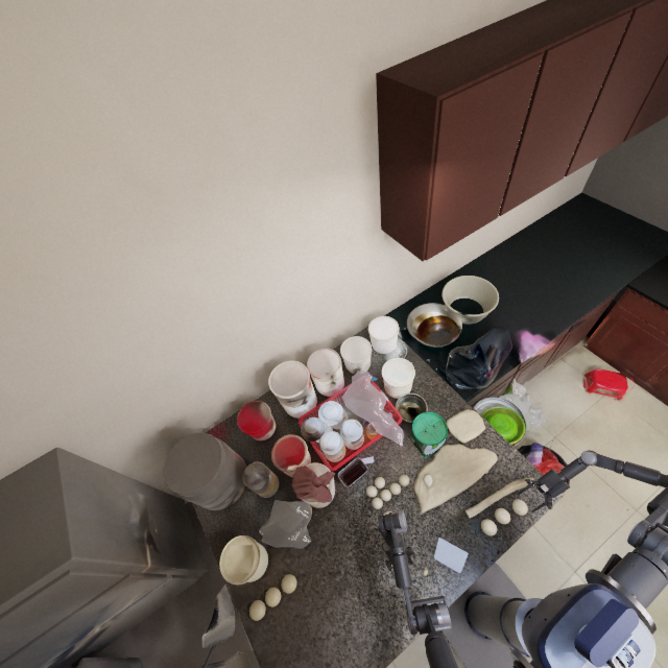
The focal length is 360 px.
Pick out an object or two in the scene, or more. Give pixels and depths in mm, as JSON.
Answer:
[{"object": "tall tub", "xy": [293, 376], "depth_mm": 1884}, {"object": "large dough sheet", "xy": [443, 469], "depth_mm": 1771}, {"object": "bottle", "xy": [255, 480], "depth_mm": 1644}, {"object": "large grey drum", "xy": [194, 475], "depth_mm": 1601}, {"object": "reddish-brown cloth", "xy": [307, 479], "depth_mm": 1646}, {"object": "black plastic bag", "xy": [485, 358], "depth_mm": 1915}]

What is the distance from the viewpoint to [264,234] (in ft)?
4.849

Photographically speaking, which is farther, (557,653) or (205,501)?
(205,501)

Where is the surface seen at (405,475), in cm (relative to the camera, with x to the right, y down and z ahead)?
(35.8, 70.7, 177.7)

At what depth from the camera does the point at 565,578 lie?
2088 millimetres

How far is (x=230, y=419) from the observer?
2.116 metres

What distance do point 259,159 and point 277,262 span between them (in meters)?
0.460

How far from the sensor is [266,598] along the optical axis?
1551 millimetres

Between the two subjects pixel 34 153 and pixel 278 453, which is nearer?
pixel 34 153

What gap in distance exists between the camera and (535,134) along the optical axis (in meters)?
1.495

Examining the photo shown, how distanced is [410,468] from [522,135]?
5.227 ft

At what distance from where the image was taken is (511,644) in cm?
138.2

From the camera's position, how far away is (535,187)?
1779 mm

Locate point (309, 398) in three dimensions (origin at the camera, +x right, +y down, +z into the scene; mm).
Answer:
(-134, 351, 1943)

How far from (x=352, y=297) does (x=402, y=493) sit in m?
1.084

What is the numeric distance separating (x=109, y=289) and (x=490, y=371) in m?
1.782

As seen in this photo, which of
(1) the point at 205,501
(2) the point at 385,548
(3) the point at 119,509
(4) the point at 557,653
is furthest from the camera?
(3) the point at 119,509

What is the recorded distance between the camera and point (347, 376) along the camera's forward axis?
217.6 cm
